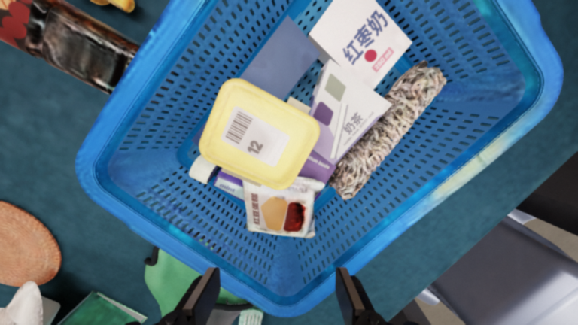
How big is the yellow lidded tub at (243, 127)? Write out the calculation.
True size ≈ 8.6 cm
Edge pixels: (209, 115), (309, 155)
Size in pixels = √((309 - 209)² + (155 - 115)²) = 108 px
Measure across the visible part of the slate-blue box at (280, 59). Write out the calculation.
True size ≈ 4.9 cm
Edge pixels: (263, 46), (303, 77)
Size in pixels = √((303 - 263)² + (77 - 46)²) = 51 px
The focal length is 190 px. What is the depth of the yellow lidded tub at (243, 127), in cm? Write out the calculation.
Distance = focal length × true size / size in pixels = 190 × 8.6 / 108 = 15.1 cm
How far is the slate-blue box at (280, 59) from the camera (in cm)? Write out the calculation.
Distance = focal length × true size / size in pixels = 190 × 4.9 / 51 = 18.3 cm
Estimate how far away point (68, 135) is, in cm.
25.2
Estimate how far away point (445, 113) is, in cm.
21.4
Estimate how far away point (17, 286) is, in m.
0.311
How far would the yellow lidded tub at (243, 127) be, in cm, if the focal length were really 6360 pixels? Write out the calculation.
Distance = focal length × true size / size in pixels = 6360 × 8.6 / 108 = 506.4 cm
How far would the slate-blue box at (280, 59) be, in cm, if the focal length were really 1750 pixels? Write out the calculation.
Distance = focal length × true size / size in pixels = 1750 × 4.9 / 51 = 168.1 cm
